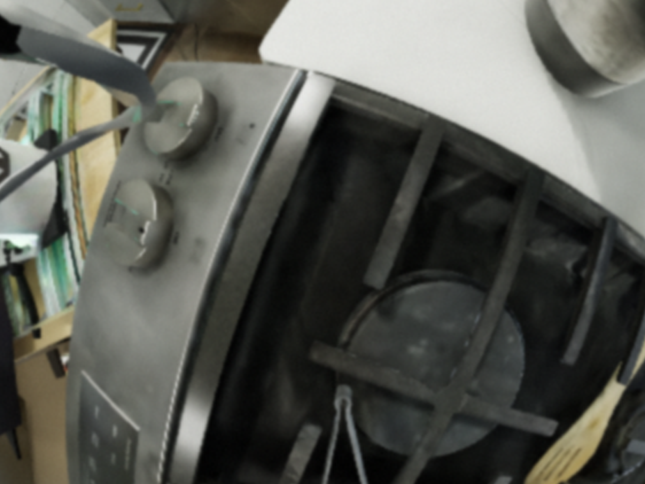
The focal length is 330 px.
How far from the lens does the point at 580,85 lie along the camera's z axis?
0.511ft

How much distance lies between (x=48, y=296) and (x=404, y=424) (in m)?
0.506

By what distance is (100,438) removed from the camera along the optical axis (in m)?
0.195

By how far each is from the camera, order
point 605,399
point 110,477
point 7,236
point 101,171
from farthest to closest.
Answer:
point 101,171, point 7,236, point 110,477, point 605,399

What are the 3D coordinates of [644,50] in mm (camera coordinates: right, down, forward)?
(156, -104, 90)

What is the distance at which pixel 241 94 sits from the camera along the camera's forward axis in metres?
0.185

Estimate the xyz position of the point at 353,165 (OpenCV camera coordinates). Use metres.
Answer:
(0.018, -0.046, 0.196)

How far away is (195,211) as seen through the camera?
18.2 cm

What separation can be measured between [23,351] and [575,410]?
2.596ft

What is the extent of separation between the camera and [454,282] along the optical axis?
173 mm

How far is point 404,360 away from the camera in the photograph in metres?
0.171

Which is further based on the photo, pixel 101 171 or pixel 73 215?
pixel 101 171

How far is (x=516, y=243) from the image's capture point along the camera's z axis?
0.144m

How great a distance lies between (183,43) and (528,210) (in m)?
1.533

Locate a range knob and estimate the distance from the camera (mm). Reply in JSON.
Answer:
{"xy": [155, 206], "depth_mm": 174}

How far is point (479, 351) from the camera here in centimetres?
14.3

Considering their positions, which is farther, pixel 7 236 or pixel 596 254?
pixel 7 236

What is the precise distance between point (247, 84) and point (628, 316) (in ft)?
1.068

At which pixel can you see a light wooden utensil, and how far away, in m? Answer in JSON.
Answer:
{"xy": [585, 442], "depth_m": 0.175}

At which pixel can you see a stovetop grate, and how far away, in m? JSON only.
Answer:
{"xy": [254, 231], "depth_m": 0.157}
